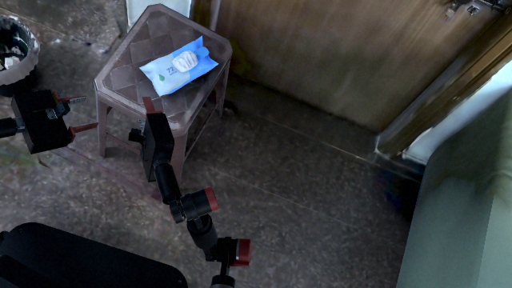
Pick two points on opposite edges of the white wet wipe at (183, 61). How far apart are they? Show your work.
Real size ≈ 6.9 cm
Edges: (176, 67), (195, 54)
Apparent size = √((195 − 176)² + (67 − 54)²) = 23 px
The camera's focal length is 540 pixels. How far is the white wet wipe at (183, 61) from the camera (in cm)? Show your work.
Distance from the camera = focal length × real size ÷ apparent size = 540 × 6.9 ÷ 23 = 162.0 cm
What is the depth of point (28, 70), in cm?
188.0
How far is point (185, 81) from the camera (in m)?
1.555
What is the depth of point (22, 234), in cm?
155.1
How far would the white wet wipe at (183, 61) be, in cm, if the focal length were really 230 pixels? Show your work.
Distance from the camera = focal length × real size ÷ apparent size = 230 × 6.9 ÷ 23 = 69.0 cm
